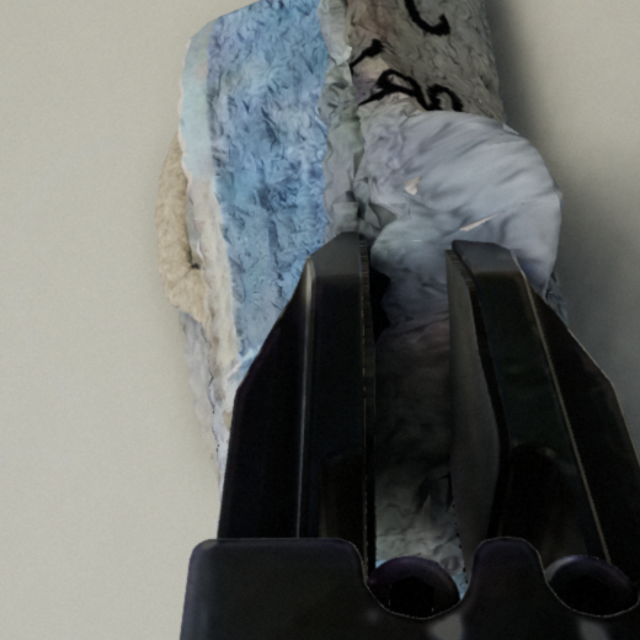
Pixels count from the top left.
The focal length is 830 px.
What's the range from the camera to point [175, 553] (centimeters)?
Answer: 22.9 cm
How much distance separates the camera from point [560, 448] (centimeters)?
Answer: 7.4 cm
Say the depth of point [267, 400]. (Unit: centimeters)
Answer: 8.8 cm
